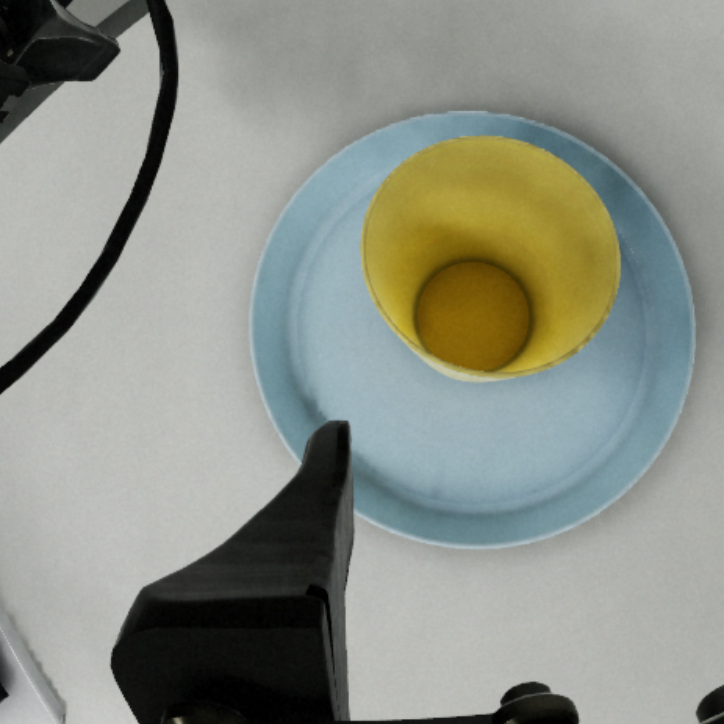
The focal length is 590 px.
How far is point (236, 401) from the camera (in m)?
0.253
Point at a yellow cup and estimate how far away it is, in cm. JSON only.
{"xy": [451, 277], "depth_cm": 24.5}
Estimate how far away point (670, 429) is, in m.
0.210
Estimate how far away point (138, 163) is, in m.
0.275
